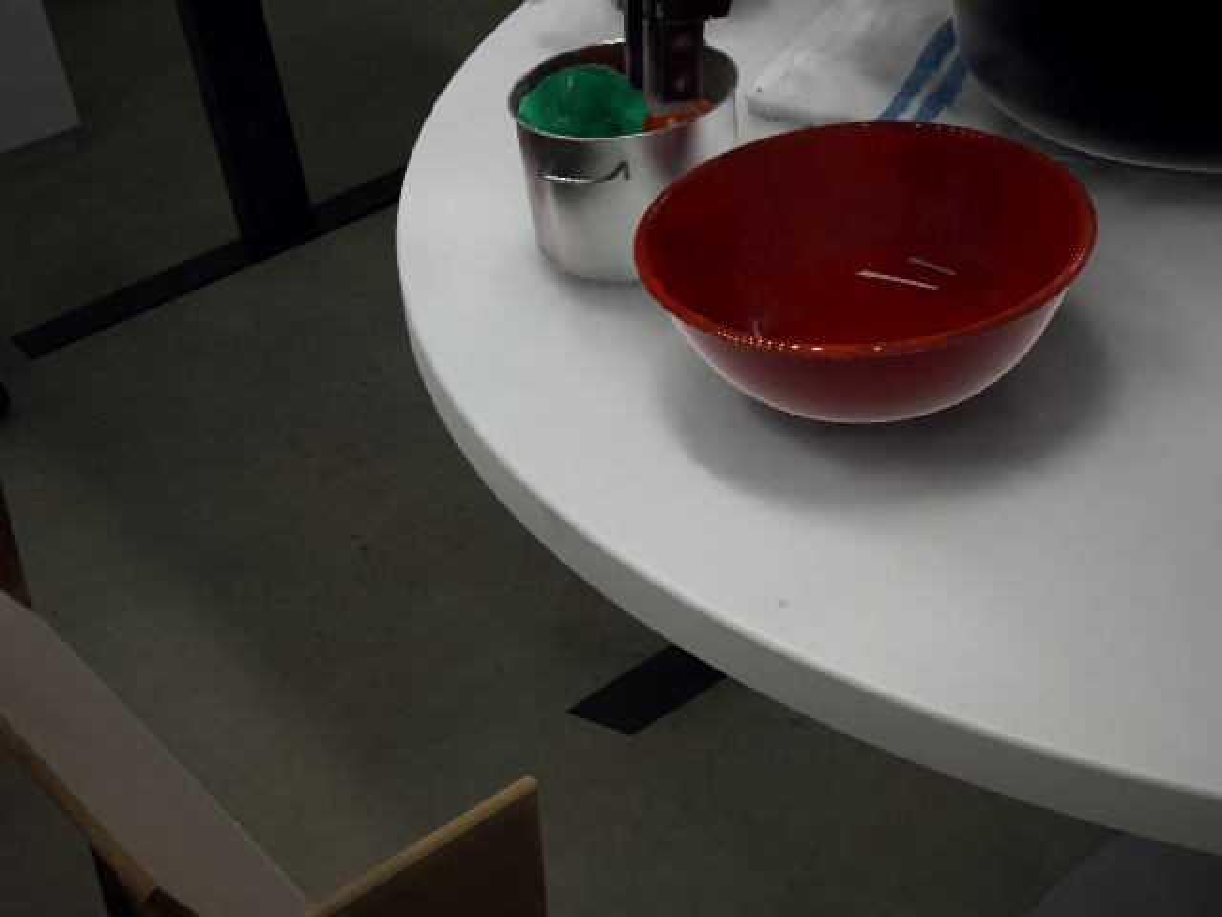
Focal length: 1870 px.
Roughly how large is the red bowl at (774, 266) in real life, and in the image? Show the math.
Real span ≈ 15.0 cm
Opposite edges: (637, 272), (1080, 272)
Span in pixels = 1080 − 637 = 443 px
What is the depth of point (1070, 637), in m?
0.560
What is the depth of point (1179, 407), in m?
0.645
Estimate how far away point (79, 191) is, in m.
2.482
